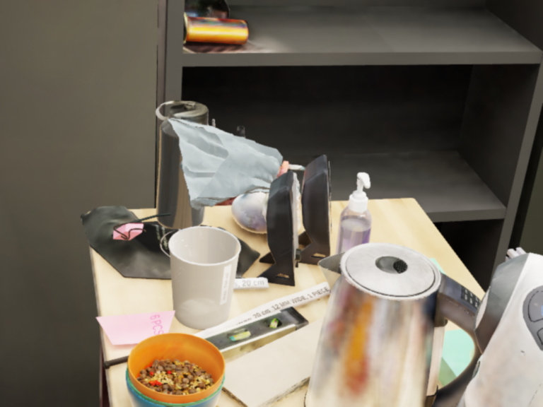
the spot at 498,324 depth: 0.82 m.
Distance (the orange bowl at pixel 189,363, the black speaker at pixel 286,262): 0.27 m.
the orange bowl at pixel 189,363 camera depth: 1.18 m.
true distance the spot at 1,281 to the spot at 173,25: 0.73 m.
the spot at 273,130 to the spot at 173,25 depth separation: 0.57 m.
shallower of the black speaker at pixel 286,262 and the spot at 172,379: The spot at 172,379.
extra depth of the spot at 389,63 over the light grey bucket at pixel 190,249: 0.79 m.
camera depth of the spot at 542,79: 2.21 m.
